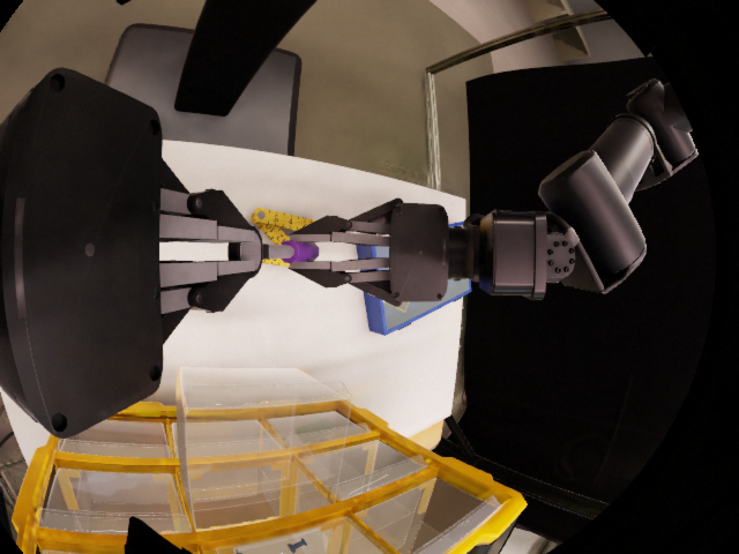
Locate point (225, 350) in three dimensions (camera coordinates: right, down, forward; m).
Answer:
(-0.176, 0.090, 0.339)

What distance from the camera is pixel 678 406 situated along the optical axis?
0.779 metres

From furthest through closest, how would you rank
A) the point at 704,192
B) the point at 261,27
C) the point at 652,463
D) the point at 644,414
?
the point at 644,414, the point at 704,192, the point at 261,27, the point at 652,463

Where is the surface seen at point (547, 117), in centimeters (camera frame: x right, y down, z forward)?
(94.8, -85.0, 127.6)

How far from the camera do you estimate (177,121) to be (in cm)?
57.3

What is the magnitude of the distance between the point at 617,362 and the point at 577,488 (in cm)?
71.2

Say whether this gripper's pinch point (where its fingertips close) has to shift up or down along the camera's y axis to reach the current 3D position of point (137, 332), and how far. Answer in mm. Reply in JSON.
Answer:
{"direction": "down", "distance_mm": 29}

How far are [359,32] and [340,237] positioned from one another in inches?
56.43

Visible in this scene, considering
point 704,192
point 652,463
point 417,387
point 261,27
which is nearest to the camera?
point 652,463

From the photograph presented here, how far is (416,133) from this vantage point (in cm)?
140.1

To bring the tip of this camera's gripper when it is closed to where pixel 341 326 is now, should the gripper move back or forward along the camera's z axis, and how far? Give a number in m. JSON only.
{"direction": "forward", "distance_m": 0.289}

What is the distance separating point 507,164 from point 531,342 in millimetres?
974

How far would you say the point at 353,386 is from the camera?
47.0 cm

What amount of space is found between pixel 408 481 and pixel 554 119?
1713mm

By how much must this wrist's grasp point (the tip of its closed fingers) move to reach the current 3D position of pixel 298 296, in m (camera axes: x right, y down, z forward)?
(-0.018, 0.040, 0.241)

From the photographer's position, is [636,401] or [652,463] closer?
[652,463]

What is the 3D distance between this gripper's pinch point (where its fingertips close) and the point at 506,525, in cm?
28.8

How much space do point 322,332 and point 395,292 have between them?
21.3 cm

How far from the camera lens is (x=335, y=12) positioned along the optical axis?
3.404 ft

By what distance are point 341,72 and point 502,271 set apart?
4.297 feet

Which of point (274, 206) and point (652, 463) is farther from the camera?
point (274, 206)

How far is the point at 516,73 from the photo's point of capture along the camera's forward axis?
1.378 meters

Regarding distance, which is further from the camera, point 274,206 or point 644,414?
point 644,414

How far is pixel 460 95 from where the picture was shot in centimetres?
164.2

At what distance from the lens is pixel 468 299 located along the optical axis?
5.698ft

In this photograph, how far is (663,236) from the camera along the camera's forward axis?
0.883 meters

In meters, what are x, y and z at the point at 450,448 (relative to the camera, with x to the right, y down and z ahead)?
(0.442, 0.932, 1.440)
